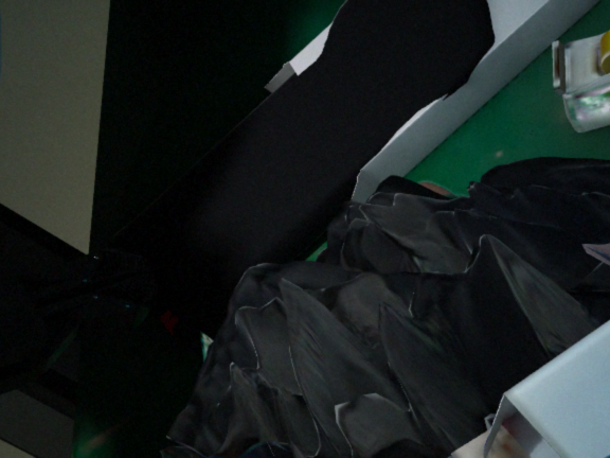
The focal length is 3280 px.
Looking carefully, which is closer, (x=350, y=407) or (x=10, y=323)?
(x=350, y=407)

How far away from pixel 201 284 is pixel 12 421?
1.046ft

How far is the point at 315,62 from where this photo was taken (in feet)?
7.974

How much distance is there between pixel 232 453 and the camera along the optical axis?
218.2 centimetres

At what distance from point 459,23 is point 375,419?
14.41 inches

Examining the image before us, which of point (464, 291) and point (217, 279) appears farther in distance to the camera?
point (217, 279)

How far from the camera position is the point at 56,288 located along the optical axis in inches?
94.60

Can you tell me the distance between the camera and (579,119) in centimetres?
230.1

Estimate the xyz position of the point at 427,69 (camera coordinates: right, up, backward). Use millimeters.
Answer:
(88, 115, -2365)

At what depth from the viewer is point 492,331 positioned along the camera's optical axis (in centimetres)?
210.5

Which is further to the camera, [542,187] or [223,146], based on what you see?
[223,146]

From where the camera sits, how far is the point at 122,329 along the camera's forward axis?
2422mm

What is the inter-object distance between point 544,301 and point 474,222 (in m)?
0.134

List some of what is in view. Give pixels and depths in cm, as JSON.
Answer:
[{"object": "long white box", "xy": [422, 134], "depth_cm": 237.0}]

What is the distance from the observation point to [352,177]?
237.1 cm

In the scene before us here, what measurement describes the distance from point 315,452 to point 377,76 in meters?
0.333

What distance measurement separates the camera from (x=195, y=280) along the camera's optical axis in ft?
7.919

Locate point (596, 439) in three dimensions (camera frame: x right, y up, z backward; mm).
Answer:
(175, -126, -1970)
